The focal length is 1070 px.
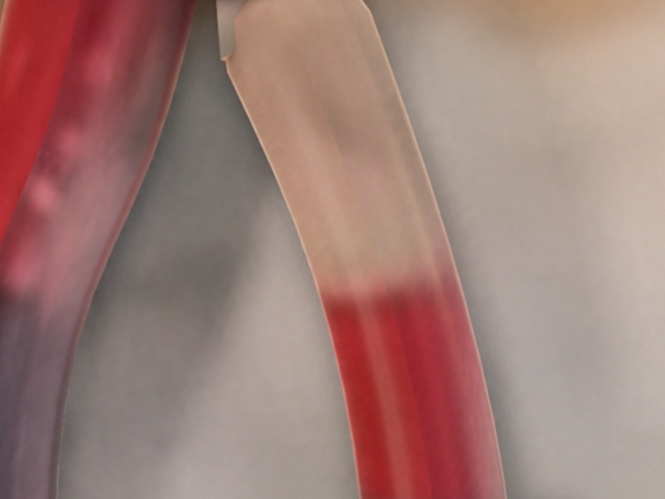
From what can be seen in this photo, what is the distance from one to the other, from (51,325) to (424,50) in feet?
0.151

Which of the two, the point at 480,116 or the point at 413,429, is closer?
the point at 413,429

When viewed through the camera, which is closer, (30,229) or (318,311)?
(30,229)

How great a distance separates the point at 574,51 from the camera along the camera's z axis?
10.8cm

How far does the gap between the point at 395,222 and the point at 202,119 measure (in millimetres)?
31

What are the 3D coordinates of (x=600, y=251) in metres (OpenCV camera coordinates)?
(0.028, 0.000, 0.110)

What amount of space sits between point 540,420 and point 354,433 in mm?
28

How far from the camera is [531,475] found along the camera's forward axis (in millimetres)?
113

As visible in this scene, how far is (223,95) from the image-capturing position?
0.359ft

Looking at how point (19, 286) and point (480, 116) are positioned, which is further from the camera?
point (480, 116)

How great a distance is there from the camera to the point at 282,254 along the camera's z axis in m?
0.111

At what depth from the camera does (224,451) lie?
0.372 feet

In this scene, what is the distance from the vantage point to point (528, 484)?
0.370 ft

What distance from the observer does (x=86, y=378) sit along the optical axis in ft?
0.370

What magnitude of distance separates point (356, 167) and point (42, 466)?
38 mm

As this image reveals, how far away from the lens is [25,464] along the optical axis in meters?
0.092

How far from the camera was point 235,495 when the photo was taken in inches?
4.48

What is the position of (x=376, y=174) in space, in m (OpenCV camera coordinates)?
(0.004, -0.006, 0.086)

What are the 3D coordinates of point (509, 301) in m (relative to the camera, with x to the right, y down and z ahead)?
(0.018, 0.005, 0.111)

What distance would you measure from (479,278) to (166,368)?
0.034m
